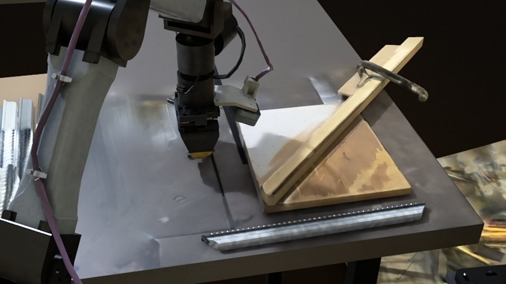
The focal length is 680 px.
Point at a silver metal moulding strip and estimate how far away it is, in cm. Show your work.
Pixel: (247, 234)
Endpoints: (206, 243), (423, 210)
Apparent size = sqrt((423 - 206)^2 + (243 - 210)^2) = 219 px
Physical size: about 31.9 cm
Distance = focal length * physical size / apparent size = 680 * 31.9 / 219 = 99.1 cm
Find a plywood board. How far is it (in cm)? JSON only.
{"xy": [295, 139], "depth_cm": 112.3}
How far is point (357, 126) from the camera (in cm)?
115.6
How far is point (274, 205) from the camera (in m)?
0.990
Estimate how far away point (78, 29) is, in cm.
69.5
